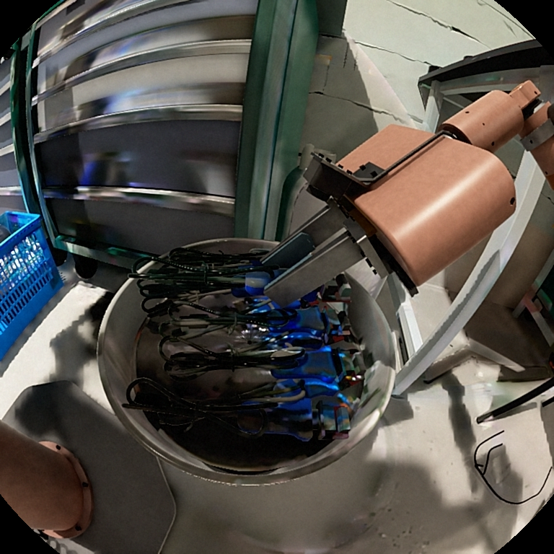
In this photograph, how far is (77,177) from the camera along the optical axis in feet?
1.30

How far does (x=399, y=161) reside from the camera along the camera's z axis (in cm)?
12.5

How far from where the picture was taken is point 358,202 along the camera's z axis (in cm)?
14.1

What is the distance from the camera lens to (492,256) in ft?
0.87

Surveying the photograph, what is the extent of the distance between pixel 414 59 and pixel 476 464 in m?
1.15

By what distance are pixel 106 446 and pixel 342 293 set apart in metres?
0.51

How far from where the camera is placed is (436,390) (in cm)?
51.8

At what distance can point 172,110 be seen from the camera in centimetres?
29.2

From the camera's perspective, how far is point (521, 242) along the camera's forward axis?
0.68 meters

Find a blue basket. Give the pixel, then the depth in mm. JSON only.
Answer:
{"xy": [25, 317], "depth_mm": 454}

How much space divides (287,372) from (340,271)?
0.09m

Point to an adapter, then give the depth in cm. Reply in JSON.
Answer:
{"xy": [194, 274], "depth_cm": 18.2}

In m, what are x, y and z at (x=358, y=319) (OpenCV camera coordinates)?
(0.101, 0.052, 0.286)

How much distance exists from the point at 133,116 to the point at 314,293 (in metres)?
0.41

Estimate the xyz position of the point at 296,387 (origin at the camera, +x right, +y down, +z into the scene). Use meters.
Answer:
(0.016, 0.090, 0.183)

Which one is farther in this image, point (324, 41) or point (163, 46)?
point (324, 41)

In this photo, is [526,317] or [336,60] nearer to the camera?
[336,60]

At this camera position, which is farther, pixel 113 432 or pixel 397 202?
pixel 113 432

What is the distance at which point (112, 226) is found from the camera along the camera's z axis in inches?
18.40
